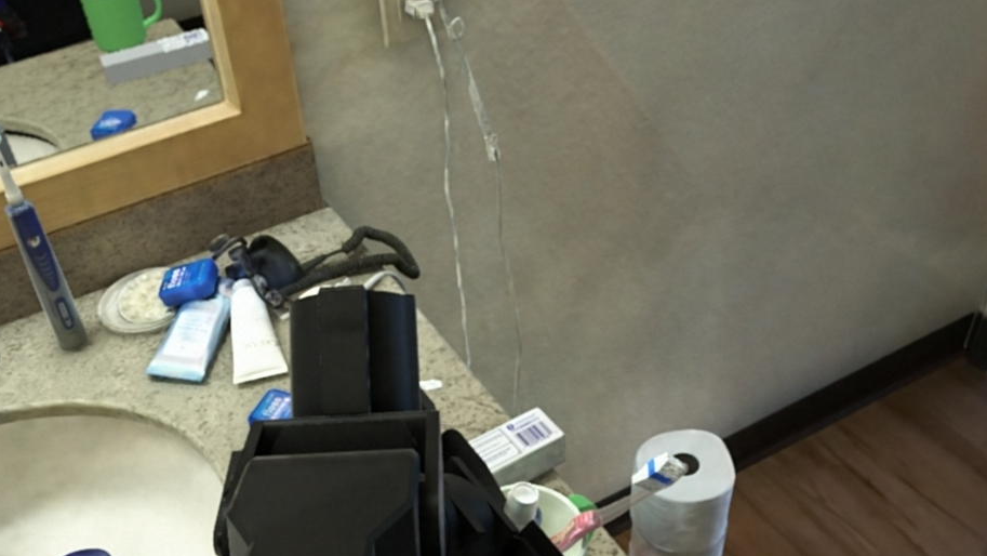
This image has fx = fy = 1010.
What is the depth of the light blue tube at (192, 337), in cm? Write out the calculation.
Actual size ~ 4.9 cm
Opposite edges: (169, 328), (217, 348)
Apparent size = sqrt((217 - 169)**2 + (348 - 328)**2) = 52 px
Depth = focal length * actual size / apparent size = 1010 * 4.9 / 52 = 95.2 cm
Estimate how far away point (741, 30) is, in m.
1.218
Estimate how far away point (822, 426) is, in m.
1.849
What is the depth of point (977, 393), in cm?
188.0
